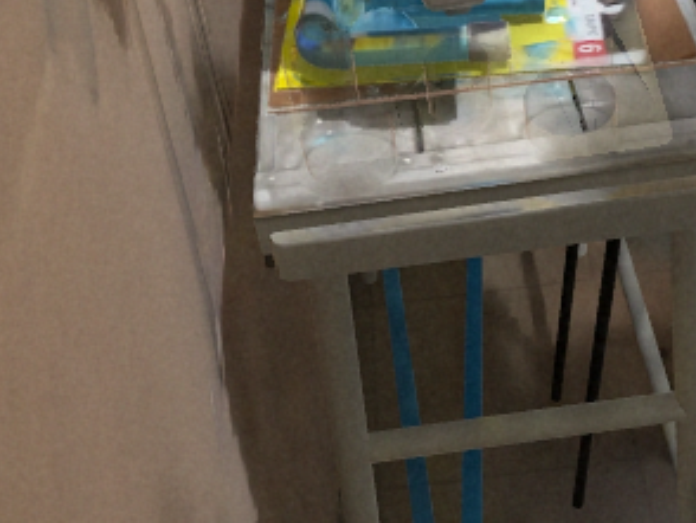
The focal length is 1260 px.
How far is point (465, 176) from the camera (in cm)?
70.2
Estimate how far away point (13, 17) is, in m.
0.404
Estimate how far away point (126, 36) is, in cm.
60.4
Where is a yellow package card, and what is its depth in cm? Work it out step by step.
Position in the image: (540, 34)
Edges: (263, 95), (645, 43)
Apparent size = sqrt((645 - 263)^2 + (95 - 43)^2) = 386 px
True size: about 22.4 cm
Distance from the camera = focal length * true size / apparent size = 1260 * 22.4 / 386 = 73.1 cm
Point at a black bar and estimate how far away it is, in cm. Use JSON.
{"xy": [604, 318], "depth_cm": 122.5}
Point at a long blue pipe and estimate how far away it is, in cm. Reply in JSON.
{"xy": [401, 344], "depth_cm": 136.8}
